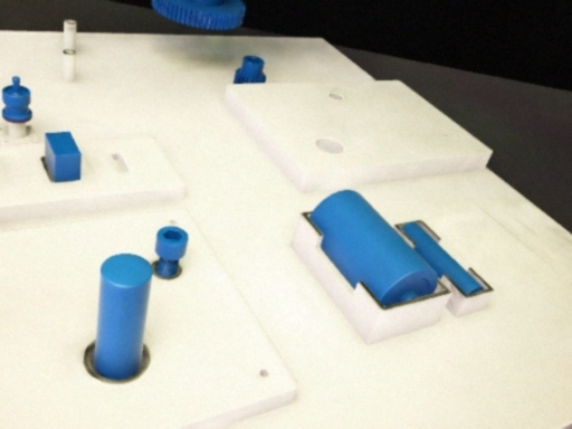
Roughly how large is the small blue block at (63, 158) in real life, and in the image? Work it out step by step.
Actual size ≈ 2.5 cm
Edges: (63, 131), (63, 182)
Size in pixels = 182 - 131 = 51 px
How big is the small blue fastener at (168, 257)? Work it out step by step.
Actual size ≈ 2.1 cm
Edges: (165, 276), (174, 225)
Size in pixels = sqrt((174 - 165)^2 + (276 - 225)^2) = 52 px
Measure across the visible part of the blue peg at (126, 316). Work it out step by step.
Actual size ≈ 1.5 cm
Edges: (97, 314), (146, 319)
Size in pixels = sqrt((146 - 97)^2 + (319 - 314)^2) = 49 px
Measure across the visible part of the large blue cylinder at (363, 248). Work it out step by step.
Actual size ≈ 6.2 cm
Edges: (319, 202), (412, 299)
Size in pixels = sqrt((412 - 319)^2 + (299 - 202)^2) = 134 px
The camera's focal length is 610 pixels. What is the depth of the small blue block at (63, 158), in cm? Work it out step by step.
Distance = focal length * actual size / size in pixels = 610 * 2.5 / 51 = 29.9 cm
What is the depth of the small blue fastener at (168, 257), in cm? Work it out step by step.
Distance = focal length * actual size / size in pixels = 610 * 2.1 / 52 = 24.6 cm
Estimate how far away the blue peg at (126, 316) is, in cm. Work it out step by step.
Distance = focal length * actual size / size in pixels = 610 * 1.5 / 49 = 18.7 cm
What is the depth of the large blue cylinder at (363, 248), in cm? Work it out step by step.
Distance = focal length * actual size / size in pixels = 610 * 6.2 / 134 = 28.2 cm
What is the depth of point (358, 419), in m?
0.224
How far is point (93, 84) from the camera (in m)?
0.386
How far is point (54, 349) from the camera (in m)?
0.208
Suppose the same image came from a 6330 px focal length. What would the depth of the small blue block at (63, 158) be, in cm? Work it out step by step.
Distance = focal length * actual size / size in pixels = 6330 * 2.5 / 51 = 310.3 cm
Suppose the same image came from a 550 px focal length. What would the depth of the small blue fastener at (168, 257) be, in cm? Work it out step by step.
Distance = focal length * actual size / size in pixels = 550 * 2.1 / 52 = 22.2 cm
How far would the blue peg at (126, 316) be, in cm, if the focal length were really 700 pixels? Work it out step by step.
Distance = focal length * actual size / size in pixels = 700 * 1.5 / 49 = 21.4 cm
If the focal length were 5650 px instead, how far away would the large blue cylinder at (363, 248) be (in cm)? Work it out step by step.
Distance = focal length * actual size / size in pixels = 5650 * 6.2 / 134 = 261.4 cm
